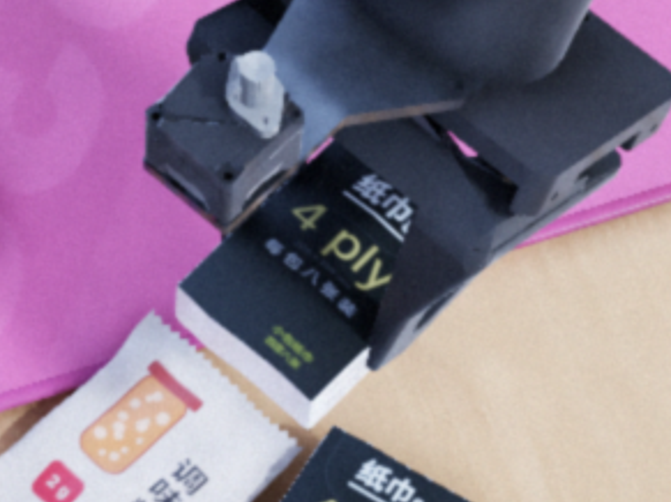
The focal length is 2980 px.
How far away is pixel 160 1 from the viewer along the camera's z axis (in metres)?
0.896

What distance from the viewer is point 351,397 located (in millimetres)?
845

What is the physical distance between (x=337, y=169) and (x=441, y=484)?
0.112 meters

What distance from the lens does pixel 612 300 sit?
86.0 centimetres

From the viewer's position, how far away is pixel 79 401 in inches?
32.66

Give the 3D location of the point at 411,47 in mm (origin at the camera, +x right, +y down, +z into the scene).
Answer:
(17, -47, 681)

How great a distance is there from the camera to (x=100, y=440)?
826 mm

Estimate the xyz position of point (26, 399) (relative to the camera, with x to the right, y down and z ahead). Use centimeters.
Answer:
(-8.7, 4.2, 83.8)

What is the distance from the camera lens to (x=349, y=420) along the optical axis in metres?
0.841

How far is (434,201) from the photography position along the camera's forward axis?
687mm

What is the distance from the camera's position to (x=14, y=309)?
850 mm

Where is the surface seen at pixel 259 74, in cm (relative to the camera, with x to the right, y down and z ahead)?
(-1.6, -3.7, 61.9)

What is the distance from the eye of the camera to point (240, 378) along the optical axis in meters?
0.846

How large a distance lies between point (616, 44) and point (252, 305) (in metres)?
0.113
